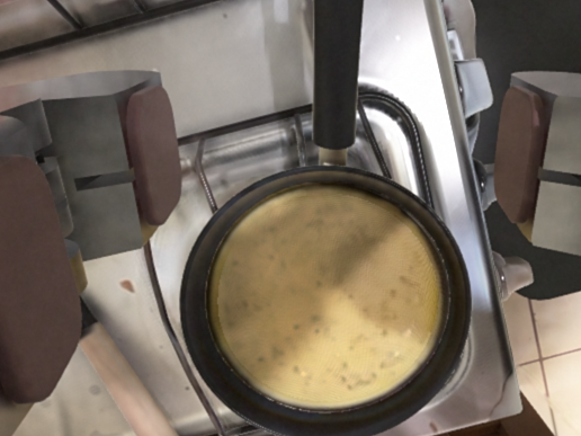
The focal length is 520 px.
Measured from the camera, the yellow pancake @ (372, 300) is 0.257 meters away.
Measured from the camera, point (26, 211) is 0.071 meters away.
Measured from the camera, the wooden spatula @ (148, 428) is 0.309 meters away.
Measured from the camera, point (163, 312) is 0.283 meters away.
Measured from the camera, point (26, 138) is 0.079 meters away.
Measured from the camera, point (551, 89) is 0.108 meters away.
